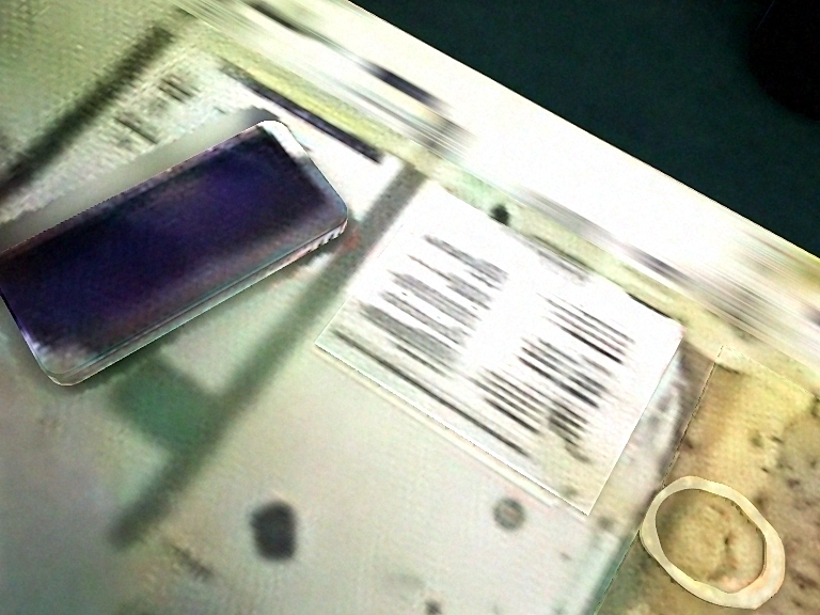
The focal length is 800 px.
The straight-line distance between the dark purple phone at (178, 271) and the white printed paper sheet at (455, 355) is 10.6 centimeters.
A gripper closing on the white printed paper sheet needs an opening of about 11.4 centimeters.
